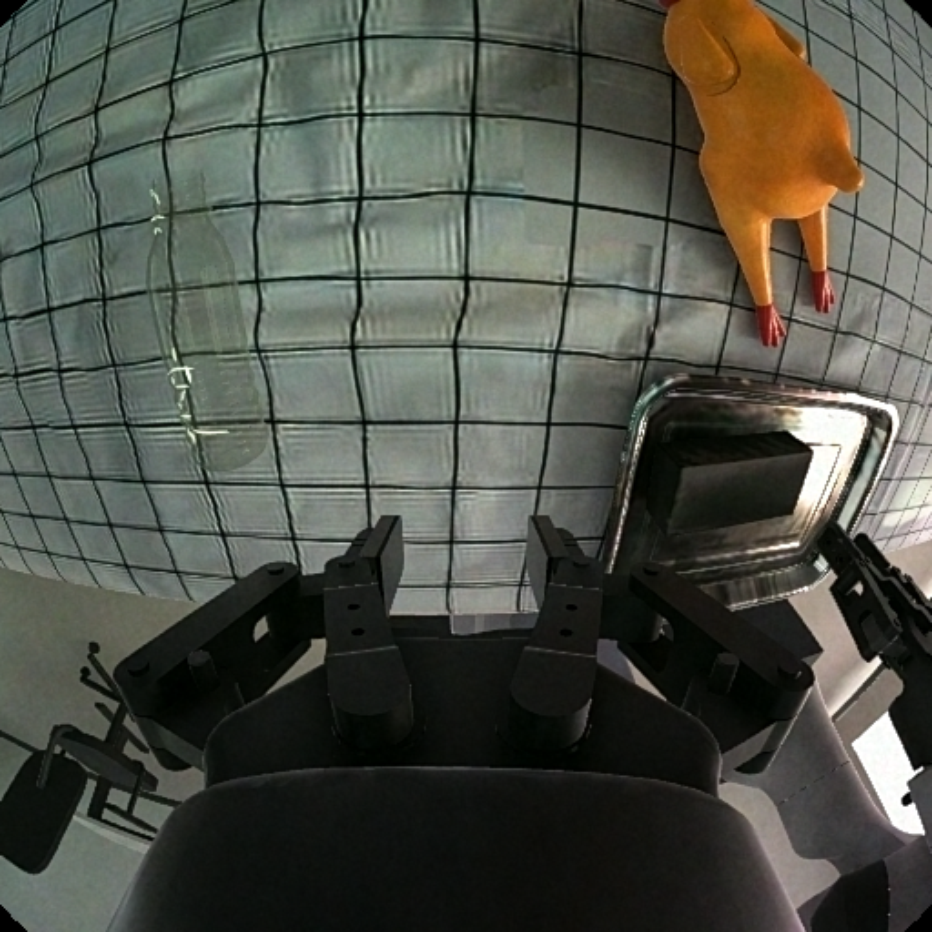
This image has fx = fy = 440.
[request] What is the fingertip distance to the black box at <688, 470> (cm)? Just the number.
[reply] 12.9
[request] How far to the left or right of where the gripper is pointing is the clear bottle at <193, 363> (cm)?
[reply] 11.1 left
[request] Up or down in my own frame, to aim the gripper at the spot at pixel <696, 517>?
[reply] down
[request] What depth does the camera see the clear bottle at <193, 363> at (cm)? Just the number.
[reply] 15.3
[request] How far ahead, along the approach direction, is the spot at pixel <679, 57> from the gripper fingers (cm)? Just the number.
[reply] 0.7
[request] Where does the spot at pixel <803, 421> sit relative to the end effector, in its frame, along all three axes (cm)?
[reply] 22.6 right, then 3.7 up, then 9.4 forward
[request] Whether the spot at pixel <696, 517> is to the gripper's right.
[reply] Yes
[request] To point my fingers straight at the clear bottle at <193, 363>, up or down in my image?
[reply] up
